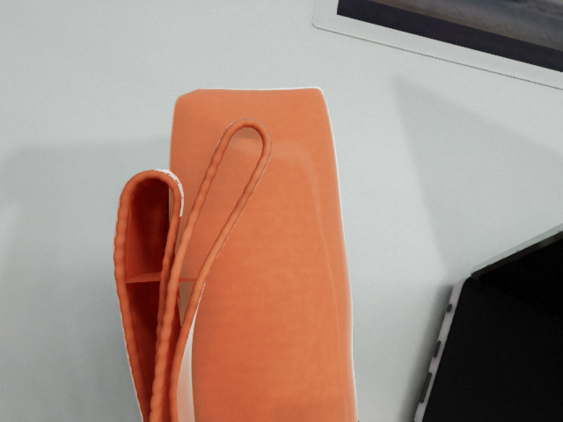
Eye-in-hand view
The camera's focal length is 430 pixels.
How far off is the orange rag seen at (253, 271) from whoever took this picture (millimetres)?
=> about 93 mm
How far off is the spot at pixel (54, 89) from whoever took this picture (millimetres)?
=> about 234 mm
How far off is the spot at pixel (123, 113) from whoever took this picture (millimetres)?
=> about 236 mm
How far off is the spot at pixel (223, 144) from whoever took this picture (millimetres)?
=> about 94 mm
